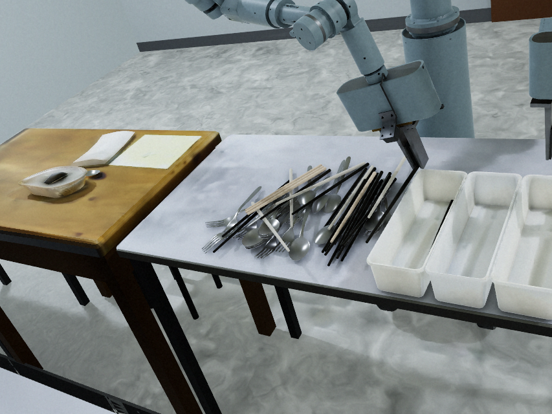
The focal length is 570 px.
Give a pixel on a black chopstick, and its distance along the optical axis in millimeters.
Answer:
(390, 206), 934 millimeters

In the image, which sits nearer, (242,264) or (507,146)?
(242,264)

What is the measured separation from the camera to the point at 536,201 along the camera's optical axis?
0.970m

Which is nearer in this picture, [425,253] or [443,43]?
[425,253]

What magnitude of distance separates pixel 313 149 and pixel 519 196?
0.539 meters

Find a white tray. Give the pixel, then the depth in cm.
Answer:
(488, 218), 98.6 cm

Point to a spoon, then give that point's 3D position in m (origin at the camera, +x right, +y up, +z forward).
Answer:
(299,250), at (0.043, -0.079, 1.039)

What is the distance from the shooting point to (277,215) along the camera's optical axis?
43.49 inches

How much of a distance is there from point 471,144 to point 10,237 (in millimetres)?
1097

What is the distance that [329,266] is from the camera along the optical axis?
96.8 cm

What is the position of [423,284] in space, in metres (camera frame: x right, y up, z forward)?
(0.221, -0.116, 0.858)

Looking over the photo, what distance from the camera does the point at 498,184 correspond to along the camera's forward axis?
0.987 m

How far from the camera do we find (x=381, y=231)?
103.0cm

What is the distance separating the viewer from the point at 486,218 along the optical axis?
0.986 meters

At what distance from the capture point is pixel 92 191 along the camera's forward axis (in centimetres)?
142.4

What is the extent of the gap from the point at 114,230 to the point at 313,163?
47.4cm

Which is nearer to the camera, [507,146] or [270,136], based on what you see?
[507,146]

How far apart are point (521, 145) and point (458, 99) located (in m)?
0.425

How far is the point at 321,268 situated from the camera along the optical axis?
98.5 centimetres

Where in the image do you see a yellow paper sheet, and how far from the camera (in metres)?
[163, 155], 1.493 metres

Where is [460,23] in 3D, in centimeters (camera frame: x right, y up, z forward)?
(48.6, 48.4, 151.0)
